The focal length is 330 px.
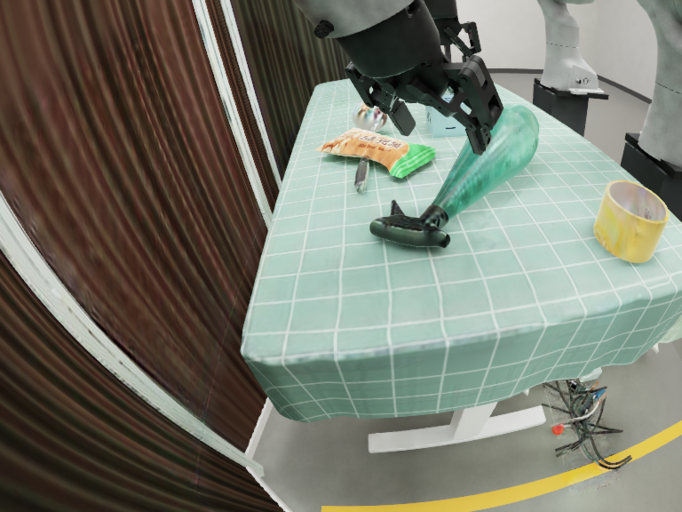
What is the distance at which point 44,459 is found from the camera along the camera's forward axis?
0.413 feet

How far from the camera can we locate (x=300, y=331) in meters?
0.296

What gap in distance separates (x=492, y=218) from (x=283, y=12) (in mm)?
1292

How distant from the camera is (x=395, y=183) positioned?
1.530 ft

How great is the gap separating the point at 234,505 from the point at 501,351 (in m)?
0.468

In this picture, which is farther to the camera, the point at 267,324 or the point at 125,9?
the point at 125,9

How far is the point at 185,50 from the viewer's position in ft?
1.701

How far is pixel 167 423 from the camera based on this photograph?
475mm

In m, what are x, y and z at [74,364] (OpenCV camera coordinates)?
(-0.323, 0.131, 0.289)

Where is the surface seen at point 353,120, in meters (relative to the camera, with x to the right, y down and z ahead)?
(0.025, -0.267, 0.608)

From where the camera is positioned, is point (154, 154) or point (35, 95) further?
point (154, 154)

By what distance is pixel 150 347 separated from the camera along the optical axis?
20.05 inches

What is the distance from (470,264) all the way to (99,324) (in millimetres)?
527

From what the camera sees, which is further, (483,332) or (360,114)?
(360,114)

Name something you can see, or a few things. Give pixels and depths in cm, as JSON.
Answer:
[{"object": "green bottle", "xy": [472, 169], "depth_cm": 35.6}, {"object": "tape roll", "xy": [631, 240], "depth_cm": 25.5}]

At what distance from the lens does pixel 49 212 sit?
322 millimetres

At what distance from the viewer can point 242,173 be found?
76.7cm

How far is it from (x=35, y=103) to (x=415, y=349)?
55.3 centimetres
